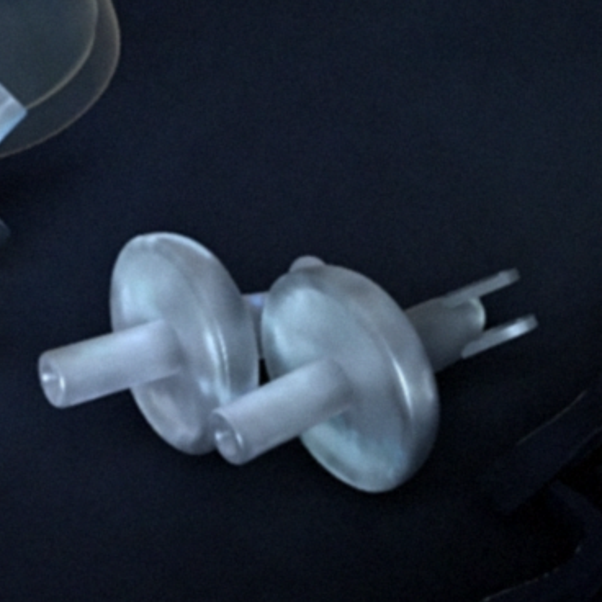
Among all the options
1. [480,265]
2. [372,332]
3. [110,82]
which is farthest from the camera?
[110,82]

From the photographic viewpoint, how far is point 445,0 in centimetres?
23.2

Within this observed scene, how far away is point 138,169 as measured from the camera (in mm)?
209

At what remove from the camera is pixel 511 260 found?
18.1 centimetres

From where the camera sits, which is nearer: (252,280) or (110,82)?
(252,280)

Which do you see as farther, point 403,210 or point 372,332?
point 403,210

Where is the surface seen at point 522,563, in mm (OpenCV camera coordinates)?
(32, 38, 145)

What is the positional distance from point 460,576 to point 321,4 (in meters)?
0.144

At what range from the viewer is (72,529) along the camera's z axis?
0.517ft

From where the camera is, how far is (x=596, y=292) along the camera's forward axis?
175 millimetres

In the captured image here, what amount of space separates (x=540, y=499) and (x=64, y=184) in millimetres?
116

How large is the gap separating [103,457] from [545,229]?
0.292ft

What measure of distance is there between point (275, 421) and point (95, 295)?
64 mm

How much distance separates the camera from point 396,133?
0.206 meters

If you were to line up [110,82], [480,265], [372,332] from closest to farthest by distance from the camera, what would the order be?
[372,332] < [480,265] < [110,82]

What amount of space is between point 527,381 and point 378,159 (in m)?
0.060

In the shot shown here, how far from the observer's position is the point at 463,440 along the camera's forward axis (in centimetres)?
15.9

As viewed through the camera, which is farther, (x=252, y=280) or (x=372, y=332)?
(x=252, y=280)

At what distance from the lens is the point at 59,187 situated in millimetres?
208

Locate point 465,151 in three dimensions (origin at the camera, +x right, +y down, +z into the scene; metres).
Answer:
(0.033, -0.030, 0.200)

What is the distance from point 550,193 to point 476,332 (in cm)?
4.8

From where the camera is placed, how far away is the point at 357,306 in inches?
5.30

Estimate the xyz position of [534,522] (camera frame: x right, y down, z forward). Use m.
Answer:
(0.035, 0.033, 0.149)
